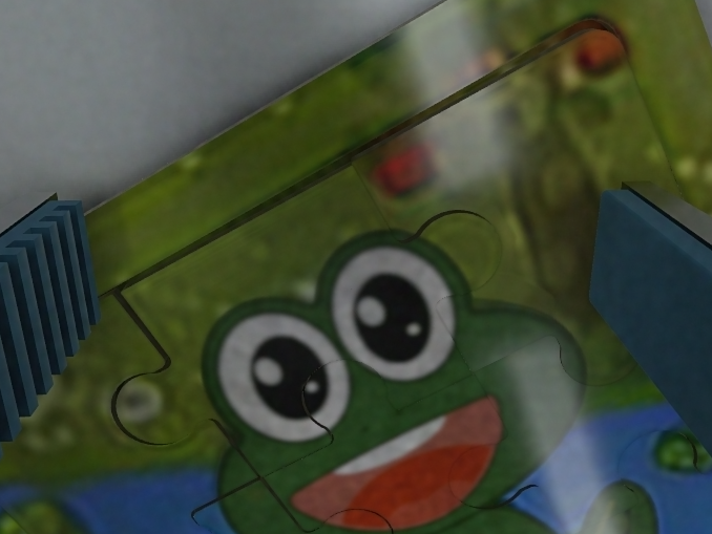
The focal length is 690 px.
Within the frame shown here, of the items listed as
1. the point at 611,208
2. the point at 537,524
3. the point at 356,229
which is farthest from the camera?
the point at 537,524

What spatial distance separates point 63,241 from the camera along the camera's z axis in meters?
0.080

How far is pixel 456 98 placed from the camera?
10.1 cm

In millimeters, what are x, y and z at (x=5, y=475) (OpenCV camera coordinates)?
(-61, 36, 121)

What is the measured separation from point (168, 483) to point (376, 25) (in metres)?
0.085

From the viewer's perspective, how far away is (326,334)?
0.112 metres

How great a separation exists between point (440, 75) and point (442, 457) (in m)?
0.066

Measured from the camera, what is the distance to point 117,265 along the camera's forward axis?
10.7 centimetres

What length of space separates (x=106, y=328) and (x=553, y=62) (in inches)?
3.13

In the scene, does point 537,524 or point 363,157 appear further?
point 537,524

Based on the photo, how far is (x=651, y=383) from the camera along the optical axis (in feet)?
0.387

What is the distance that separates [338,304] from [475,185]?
29 mm

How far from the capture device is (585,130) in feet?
0.331

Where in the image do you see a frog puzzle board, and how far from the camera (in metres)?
[283, 155], 0.101 metres

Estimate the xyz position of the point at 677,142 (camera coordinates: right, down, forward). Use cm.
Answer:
(4.8, -1.9, 10.2)

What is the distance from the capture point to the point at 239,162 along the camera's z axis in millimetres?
101

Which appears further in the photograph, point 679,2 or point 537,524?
point 537,524

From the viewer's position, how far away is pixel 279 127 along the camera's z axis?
0.327 feet
